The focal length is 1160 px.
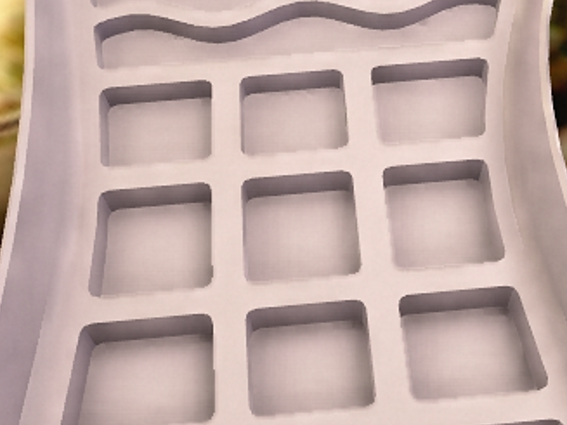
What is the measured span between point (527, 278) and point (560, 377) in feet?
0.042

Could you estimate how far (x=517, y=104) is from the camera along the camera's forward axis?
0.469 feet

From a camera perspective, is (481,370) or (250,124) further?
(250,124)

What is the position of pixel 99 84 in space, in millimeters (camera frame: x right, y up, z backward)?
(-24, 17, -153)

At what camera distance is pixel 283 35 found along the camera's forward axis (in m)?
0.162

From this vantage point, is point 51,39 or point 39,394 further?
point 51,39

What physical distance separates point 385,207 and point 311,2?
0.038m

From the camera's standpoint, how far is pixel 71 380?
127 mm

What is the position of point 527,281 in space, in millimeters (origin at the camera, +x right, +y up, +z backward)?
(28, -8, -129)

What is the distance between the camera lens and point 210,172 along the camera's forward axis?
0.466 ft

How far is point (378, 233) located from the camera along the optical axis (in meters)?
0.135

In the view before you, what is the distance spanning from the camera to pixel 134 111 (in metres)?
0.155

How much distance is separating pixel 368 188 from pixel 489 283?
20 mm

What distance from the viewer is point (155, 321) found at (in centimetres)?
13.1

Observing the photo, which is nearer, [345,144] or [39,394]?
[39,394]

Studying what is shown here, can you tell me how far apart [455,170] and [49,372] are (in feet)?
0.176

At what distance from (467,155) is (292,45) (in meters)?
0.033

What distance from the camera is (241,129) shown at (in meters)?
0.148

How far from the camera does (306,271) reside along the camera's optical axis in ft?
0.452

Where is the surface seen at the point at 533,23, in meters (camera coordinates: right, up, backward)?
(0.032, 0.024, -0.148)
